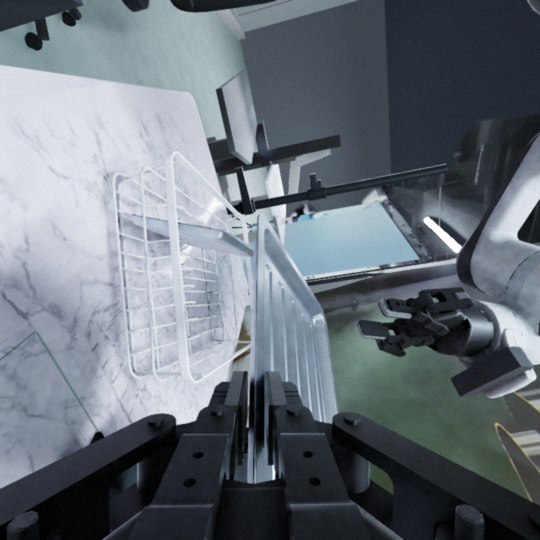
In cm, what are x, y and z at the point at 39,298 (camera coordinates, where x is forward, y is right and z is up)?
(29.8, -21.9, -2.7)

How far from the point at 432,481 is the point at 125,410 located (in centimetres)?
40.7

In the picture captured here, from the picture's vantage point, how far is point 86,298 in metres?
0.36

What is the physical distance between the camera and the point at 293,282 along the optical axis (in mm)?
255

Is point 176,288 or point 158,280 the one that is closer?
point 176,288

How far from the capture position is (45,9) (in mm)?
429

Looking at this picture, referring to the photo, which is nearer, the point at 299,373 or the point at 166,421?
the point at 166,421

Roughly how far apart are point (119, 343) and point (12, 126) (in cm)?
25.8

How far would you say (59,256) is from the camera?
32.9 centimetres

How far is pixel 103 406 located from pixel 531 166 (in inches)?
25.11

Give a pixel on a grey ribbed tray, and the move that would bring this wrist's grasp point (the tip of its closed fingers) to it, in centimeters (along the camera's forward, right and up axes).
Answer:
(207, 234), offset (25.8, -7.4, 10.3)

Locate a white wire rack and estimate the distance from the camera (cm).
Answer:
(181, 313), 37.0 cm

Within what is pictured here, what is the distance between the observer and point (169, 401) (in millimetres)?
499

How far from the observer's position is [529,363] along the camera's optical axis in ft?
1.21

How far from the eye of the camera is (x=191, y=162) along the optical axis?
2.542 feet

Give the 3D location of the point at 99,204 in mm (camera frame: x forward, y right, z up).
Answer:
(406, -221, 85)

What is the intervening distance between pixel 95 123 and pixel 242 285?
2.356 ft

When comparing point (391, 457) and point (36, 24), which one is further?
point (36, 24)

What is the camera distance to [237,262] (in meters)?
1.06
